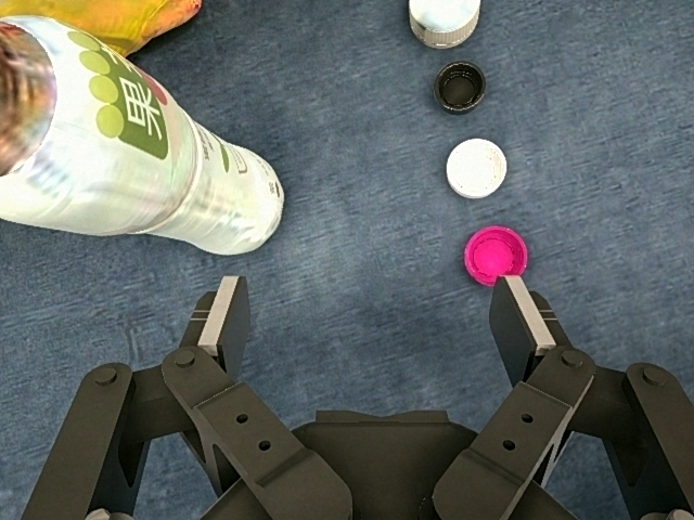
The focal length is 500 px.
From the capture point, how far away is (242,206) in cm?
25.5

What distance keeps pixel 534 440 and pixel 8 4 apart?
34.9cm

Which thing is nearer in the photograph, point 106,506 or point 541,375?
point 106,506

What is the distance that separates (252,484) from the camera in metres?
0.097

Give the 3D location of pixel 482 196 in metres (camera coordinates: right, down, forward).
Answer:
(0.077, -0.036, 0.286)

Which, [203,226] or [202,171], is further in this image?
[203,226]

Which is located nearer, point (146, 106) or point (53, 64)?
point (53, 64)

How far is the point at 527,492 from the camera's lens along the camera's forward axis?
10.0 cm

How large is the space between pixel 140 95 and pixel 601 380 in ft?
0.517

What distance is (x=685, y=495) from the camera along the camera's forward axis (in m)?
0.098

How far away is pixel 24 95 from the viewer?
128 mm

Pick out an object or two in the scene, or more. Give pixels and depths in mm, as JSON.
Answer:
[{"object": "white cap", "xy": [474, 164], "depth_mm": 292}, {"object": "white bottle", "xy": [118, 150], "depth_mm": 147}, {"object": "black cap", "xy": [463, 79], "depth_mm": 296}, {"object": "pink cap", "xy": [497, 247], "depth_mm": 287}]

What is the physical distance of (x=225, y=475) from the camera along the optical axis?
11.9 cm

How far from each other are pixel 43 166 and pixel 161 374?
6.5 cm

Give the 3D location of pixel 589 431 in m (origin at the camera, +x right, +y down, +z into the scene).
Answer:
(0.064, 0.046, 0.133)

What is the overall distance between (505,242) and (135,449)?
0.722 feet

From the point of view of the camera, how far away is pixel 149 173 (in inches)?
6.48

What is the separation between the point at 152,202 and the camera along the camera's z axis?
175 millimetres
